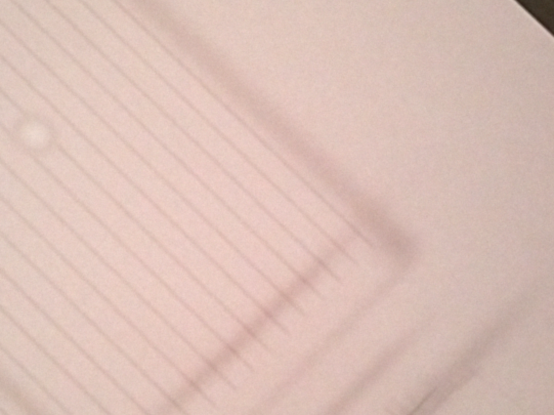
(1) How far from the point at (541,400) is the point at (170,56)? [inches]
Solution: 7.2 inches.
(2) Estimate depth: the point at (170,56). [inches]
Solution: 32.2 inches.
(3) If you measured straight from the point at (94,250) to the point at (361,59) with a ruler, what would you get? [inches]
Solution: 5.4 inches.
